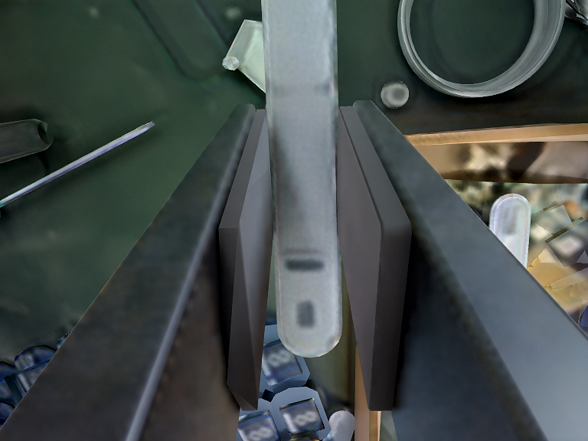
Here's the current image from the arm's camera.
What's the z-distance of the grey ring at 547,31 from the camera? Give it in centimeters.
Roughly 16.2 cm.
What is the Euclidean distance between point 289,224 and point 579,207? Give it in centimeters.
Roughly 13.1 cm.
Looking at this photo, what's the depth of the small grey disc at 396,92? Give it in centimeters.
Roughly 17.0 cm.
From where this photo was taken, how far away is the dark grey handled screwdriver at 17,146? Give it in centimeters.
Roughly 16.2 cm.
